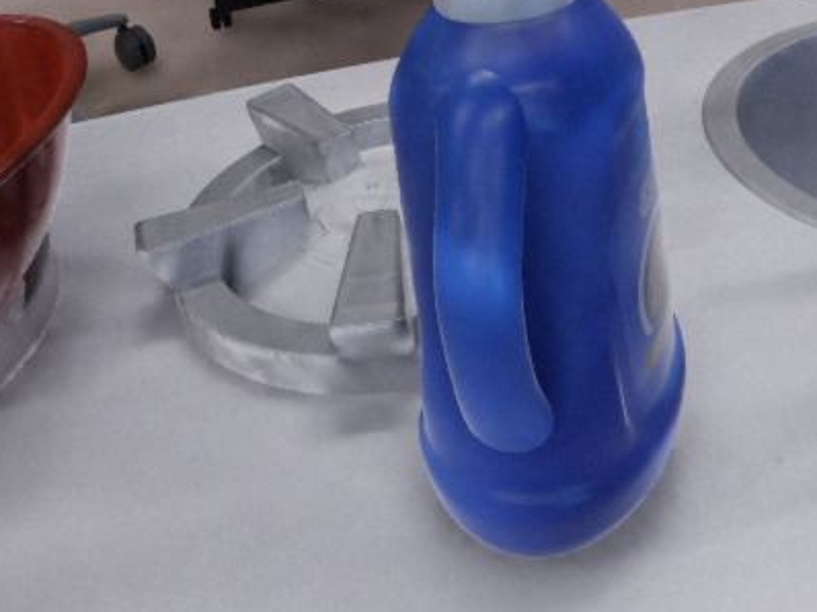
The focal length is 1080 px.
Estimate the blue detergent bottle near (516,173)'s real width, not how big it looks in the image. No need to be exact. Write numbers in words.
five centimetres

